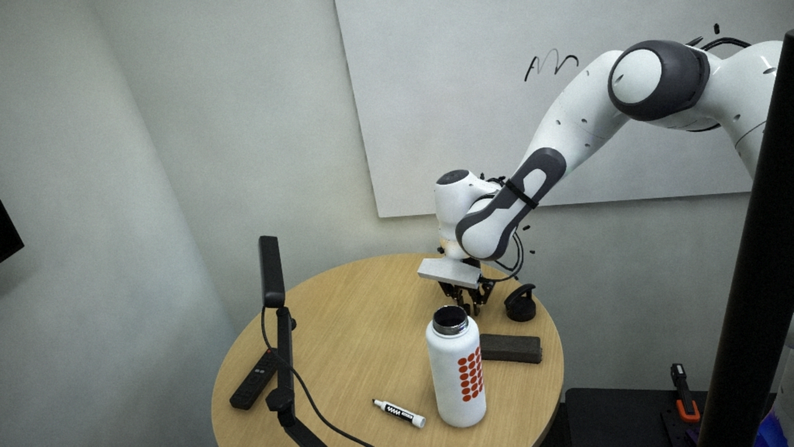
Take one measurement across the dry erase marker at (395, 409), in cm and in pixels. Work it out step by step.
True span ≈ 11.7 cm
Edges: (372, 399), (424, 423)
Span in pixels = sqrt((424 - 372)^2 + (423 - 399)^2) = 57 px
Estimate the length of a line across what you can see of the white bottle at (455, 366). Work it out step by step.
True span ≈ 8.7 cm
Edges: (432, 370), (481, 362)
Span in pixels = sqrt((481 - 432)^2 + (370 - 362)^2) = 50 px
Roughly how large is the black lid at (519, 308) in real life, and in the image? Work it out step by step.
True span ≈ 8.0 cm
Edges: (519, 286), (519, 322)
Span in pixels = 322 - 286 = 36 px
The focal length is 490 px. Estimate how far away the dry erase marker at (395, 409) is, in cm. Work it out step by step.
Depth = focal length * true span / span in pixels = 490 * 11.7 / 57 = 100.6 cm
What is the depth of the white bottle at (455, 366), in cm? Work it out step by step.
Depth = focal length * true span / span in pixels = 490 * 8.7 / 50 = 85.3 cm
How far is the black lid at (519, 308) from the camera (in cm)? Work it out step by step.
Depth = focal length * true span / span in pixels = 490 * 8.0 / 36 = 108.9 cm
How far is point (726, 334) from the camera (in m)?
0.270
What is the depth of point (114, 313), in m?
1.211
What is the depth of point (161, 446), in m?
1.345
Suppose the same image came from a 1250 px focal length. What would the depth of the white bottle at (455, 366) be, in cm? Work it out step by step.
Depth = focal length * true span / span in pixels = 1250 * 8.7 / 50 = 217.5 cm
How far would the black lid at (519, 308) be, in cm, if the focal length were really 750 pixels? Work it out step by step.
Depth = focal length * true span / span in pixels = 750 * 8.0 / 36 = 166.7 cm
